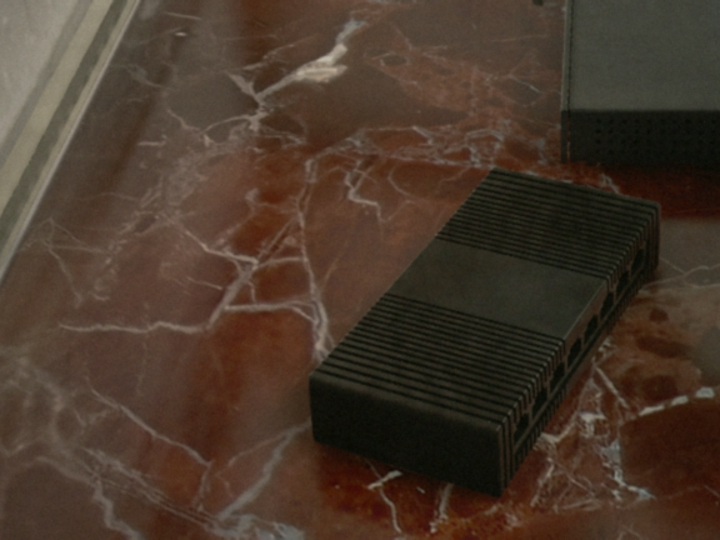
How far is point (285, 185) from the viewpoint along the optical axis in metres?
0.680

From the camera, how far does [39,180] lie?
74.4cm

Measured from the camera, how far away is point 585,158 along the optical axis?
2.216 ft

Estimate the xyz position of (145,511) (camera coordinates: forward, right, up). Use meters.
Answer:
(0.525, -0.067, -0.075)

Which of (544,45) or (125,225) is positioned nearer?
(125,225)

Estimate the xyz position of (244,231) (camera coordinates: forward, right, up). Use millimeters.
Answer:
(654, -45, 15)

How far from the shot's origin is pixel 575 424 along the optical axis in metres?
0.546

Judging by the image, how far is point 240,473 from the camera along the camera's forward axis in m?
0.537

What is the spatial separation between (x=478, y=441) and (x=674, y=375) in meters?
0.090

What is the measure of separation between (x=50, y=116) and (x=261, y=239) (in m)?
0.190

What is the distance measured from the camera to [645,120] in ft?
2.174

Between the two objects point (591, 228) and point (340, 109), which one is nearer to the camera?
point (591, 228)

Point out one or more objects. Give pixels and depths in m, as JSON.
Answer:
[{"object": "black network switch", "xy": [465, 354], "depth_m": 0.536}]

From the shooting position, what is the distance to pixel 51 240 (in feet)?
2.156

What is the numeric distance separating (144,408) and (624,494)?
0.536 feet

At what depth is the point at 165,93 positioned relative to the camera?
2.467 feet

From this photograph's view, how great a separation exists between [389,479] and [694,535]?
3.78 inches
